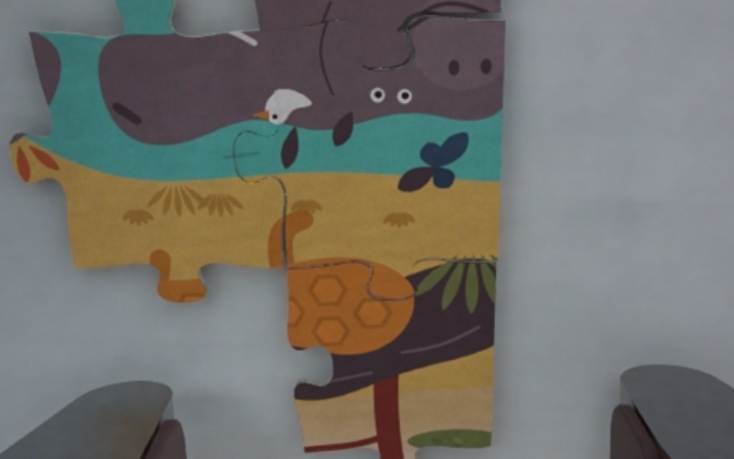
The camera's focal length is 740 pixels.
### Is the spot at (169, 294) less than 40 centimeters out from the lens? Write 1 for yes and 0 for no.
1

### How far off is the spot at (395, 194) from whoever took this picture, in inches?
6.9 inches, roughly.

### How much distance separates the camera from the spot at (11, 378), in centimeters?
It's about 20.0 centimeters away.

